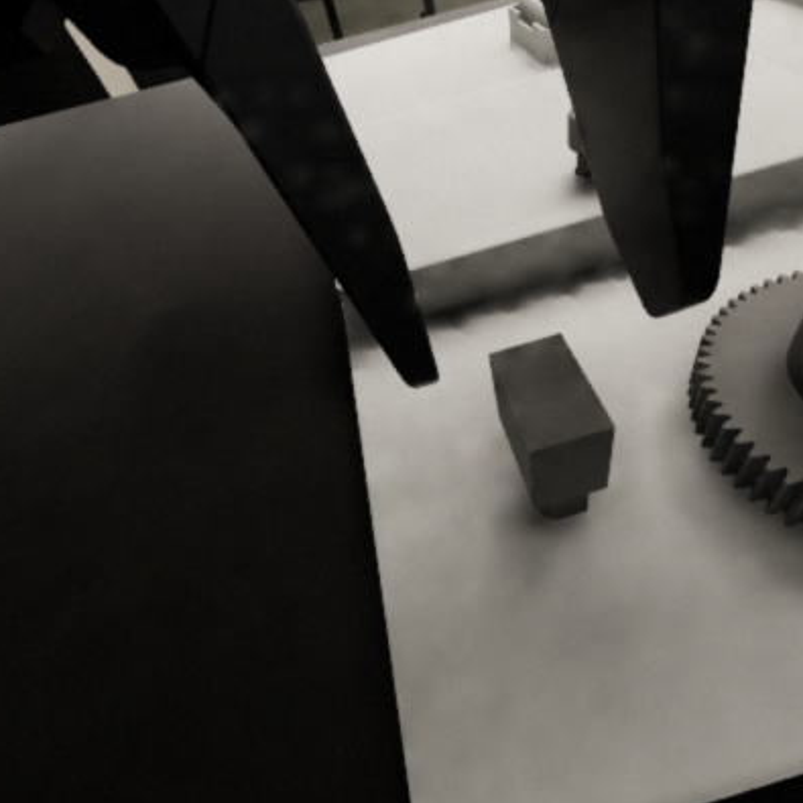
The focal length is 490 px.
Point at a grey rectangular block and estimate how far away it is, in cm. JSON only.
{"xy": [547, 375], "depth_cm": 7.4}
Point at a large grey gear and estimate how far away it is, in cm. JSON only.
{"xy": [793, 409], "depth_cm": 8.2}
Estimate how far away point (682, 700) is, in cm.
6.9
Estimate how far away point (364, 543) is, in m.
0.099
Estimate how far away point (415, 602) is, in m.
0.083
